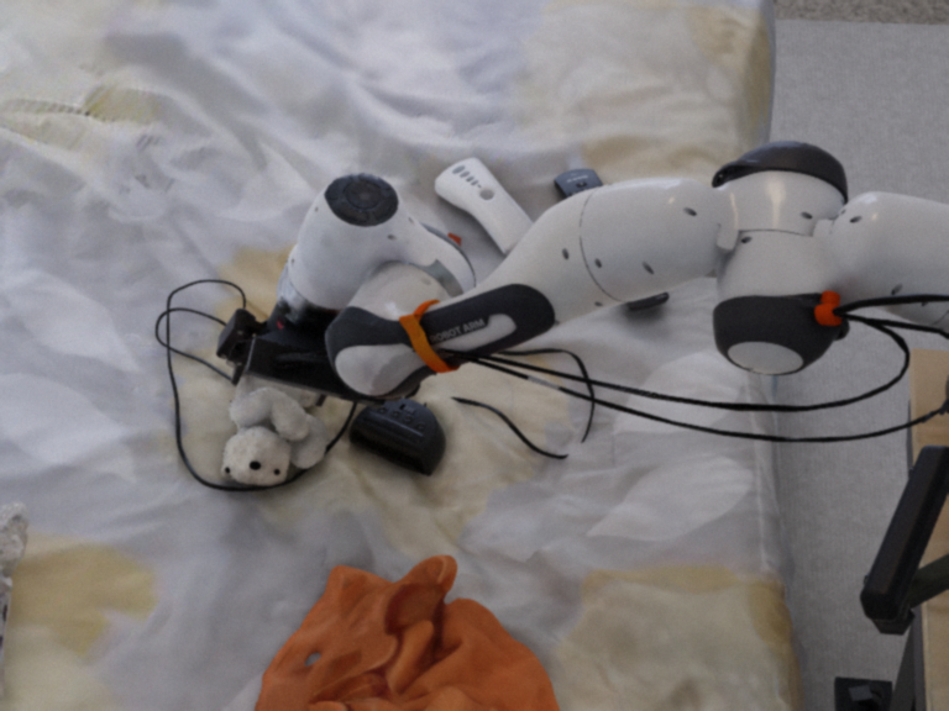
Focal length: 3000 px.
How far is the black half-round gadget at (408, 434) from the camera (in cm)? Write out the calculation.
Physical size ~ 9.9 cm
Endpoints: (360, 412), (445, 451)
Size in pixels = sqrt((445 - 360)**2 + (451 - 412)**2) = 94 px
Depth = focal length * physical size / size in pixels = 3000 * 9.9 / 94 = 316.0 cm
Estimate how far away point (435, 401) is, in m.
3.21
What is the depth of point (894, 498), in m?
4.00
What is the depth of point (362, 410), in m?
3.17
